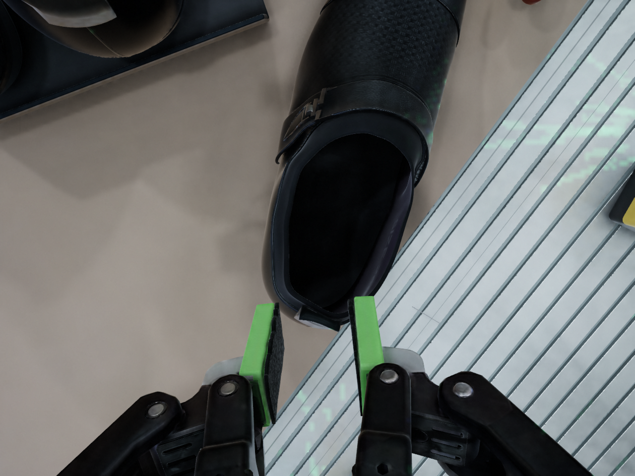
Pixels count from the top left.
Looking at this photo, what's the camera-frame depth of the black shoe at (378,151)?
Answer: 27.6 cm.
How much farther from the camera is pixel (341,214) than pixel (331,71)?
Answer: 4.3 cm.
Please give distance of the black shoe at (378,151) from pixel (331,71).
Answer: 6.3 cm.
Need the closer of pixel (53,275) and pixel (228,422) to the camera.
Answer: Pixel (228,422).
